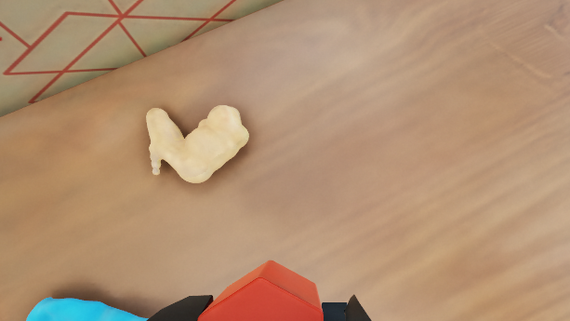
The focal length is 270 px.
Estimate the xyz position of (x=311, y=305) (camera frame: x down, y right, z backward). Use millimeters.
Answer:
(36, 7, -66)

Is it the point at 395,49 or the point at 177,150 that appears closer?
the point at 177,150

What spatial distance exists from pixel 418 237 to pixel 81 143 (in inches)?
8.37

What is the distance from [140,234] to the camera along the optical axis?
164 mm

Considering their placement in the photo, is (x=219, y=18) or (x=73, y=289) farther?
(x=219, y=18)

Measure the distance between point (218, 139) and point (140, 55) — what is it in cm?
9.0

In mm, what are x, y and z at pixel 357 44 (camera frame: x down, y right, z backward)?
(-78, 49, -182)

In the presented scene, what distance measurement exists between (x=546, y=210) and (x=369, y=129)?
4.51 inches

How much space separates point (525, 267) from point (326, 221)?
117mm

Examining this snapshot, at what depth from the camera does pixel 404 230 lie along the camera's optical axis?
0.156 m

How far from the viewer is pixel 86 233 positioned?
0.546ft

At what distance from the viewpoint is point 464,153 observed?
16.3 cm

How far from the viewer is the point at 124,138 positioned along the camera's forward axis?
17.7 centimetres

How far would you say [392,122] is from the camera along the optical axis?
0.170 meters

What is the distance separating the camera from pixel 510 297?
14.5 cm

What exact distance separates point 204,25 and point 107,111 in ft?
0.273

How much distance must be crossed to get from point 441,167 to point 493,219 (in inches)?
1.64

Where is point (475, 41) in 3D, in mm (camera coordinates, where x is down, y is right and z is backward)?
(-80, 128, -178)

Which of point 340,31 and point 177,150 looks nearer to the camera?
point 177,150

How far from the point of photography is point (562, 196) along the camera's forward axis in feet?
0.507

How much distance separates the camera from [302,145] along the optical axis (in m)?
0.170
